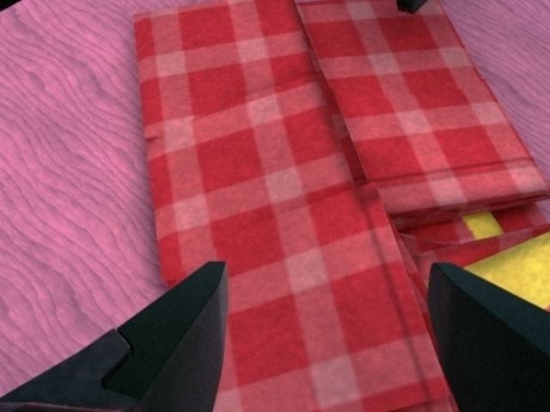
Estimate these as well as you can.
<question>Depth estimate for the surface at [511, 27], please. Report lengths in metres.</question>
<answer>0.332 metres</answer>
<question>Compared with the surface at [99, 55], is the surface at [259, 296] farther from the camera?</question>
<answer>no</answer>
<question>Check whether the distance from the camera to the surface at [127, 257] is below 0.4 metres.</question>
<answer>yes</answer>
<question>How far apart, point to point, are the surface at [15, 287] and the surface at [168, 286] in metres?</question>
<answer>0.061 metres</answer>
